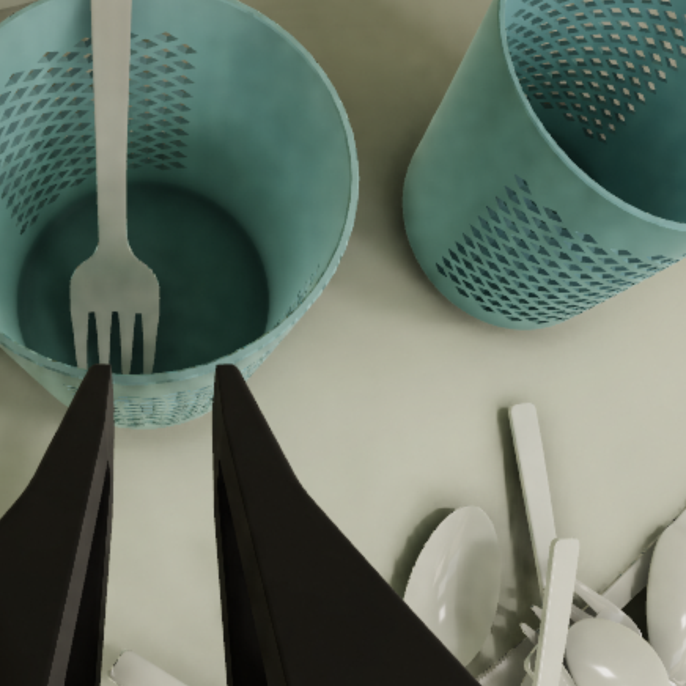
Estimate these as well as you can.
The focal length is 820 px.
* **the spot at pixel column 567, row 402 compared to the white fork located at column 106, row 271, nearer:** white fork located at column 106, row 271
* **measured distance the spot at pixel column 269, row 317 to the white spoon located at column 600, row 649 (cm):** 14.7
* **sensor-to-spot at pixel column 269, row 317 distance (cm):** 25.7
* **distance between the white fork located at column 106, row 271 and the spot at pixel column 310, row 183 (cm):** 6.5
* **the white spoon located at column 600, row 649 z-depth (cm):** 23.3
